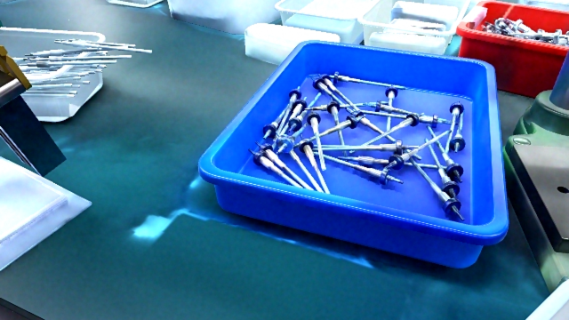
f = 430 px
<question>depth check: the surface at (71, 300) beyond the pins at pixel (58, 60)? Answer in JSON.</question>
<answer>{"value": false}</answer>
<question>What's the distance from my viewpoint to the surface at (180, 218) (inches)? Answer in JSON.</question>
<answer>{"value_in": 14.1}</answer>
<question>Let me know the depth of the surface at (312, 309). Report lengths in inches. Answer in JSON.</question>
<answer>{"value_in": 11.3}</answer>
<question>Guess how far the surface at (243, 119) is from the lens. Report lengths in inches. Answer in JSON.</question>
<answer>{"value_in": 15.6}</answer>
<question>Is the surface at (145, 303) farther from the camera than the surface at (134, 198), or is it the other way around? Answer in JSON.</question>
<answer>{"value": "surface at (134, 198)"}</answer>
